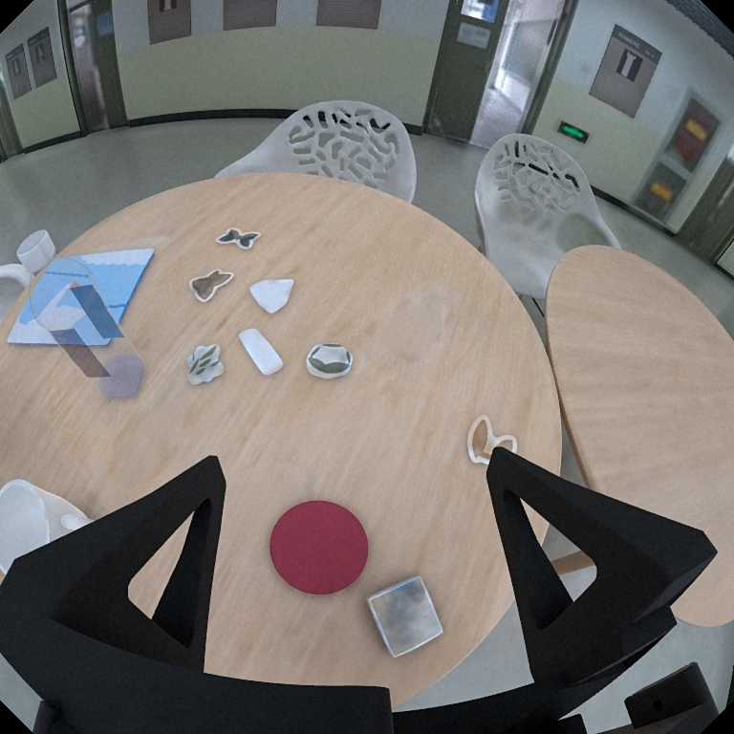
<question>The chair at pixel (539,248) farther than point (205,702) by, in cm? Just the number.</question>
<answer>117.5</answer>
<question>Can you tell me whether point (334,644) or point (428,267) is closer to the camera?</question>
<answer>point (334,644)</answer>
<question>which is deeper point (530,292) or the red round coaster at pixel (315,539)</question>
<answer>point (530,292)</answer>
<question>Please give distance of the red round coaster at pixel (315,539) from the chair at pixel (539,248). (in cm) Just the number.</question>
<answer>133.8</answer>
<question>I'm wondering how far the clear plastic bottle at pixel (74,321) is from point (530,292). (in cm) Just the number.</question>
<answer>115.0</answer>
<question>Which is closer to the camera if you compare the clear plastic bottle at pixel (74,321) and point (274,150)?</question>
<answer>clear plastic bottle at pixel (74,321)</answer>
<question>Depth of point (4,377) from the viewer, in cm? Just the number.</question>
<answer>30.7</answer>
